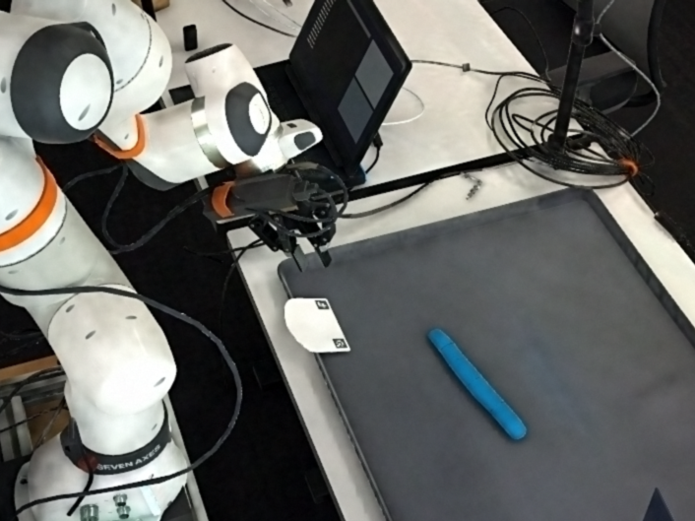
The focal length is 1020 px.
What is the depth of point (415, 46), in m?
2.21
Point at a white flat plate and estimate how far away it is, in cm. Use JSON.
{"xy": [322, 336], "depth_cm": 164.5}
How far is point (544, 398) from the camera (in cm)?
161.8
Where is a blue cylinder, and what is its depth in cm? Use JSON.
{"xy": [511, 419], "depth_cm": 155.8}
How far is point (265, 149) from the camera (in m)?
1.39
